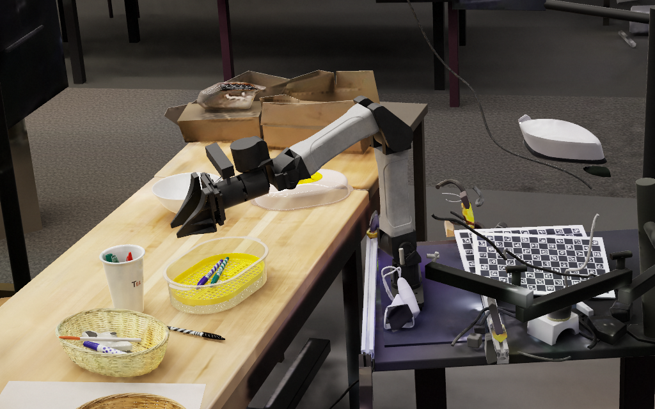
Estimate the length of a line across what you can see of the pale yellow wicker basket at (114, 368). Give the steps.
True span ≈ 21.8 cm
Edges: (55, 335), (166, 348)
Apparent span = √((166 − 55)² + (348 − 335)²) = 112 px
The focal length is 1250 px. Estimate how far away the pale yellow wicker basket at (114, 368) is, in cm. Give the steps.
Depth = focal length × true span ÷ apparent span = 1250 × 21.8 ÷ 112 = 243.3 cm
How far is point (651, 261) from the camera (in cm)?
249.5
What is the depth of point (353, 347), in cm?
329.4
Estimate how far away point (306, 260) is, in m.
2.767
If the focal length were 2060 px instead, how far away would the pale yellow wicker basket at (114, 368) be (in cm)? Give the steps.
Depth = focal length × true span ÷ apparent span = 2060 × 21.8 ÷ 112 = 401.0 cm
